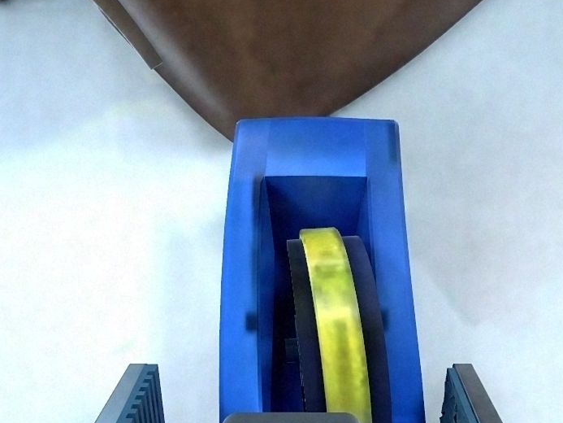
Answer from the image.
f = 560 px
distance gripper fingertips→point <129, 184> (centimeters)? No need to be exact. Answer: 16 cm away.
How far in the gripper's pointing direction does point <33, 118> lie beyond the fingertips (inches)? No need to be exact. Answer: About 6 in along the axis.
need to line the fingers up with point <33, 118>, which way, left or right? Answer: Easy: left.
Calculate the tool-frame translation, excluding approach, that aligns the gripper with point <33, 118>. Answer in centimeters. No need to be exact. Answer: You'd move 14 cm to the left and 6 cm up.
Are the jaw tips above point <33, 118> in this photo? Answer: No.
